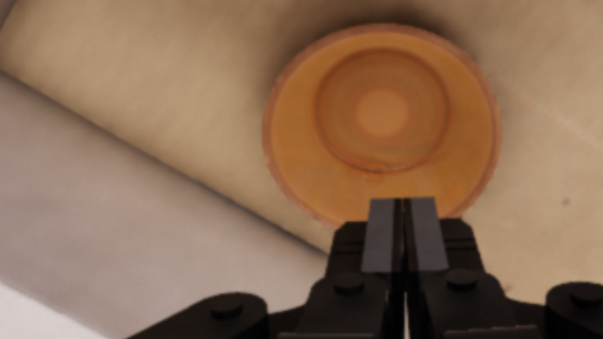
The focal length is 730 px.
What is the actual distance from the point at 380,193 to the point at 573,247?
0.277 ft

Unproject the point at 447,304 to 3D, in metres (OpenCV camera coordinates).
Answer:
(0.022, 0.020, 0.108)

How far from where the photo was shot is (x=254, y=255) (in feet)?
0.888

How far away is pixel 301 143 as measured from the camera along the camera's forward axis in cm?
26.4

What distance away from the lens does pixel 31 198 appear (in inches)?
8.99

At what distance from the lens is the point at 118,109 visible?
0.275m

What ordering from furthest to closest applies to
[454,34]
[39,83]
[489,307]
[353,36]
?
[39,83]
[454,34]
[353,36]
[489,307]

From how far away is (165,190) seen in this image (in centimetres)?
27.1

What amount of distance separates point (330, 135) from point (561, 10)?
0.308 feet

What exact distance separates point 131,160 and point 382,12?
0.105 meters

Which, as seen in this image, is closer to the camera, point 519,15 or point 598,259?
point 519,15

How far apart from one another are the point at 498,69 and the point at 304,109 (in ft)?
0.232

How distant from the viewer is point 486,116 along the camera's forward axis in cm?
24.1

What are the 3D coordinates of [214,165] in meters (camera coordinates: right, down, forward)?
(-0.032, -0.002, 0.283)

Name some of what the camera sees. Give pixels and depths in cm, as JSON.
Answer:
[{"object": "orange-brown bowl", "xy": [377, 116], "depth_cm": 26.6}]

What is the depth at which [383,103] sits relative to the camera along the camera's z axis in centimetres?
26.3

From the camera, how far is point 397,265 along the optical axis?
0.406 feet
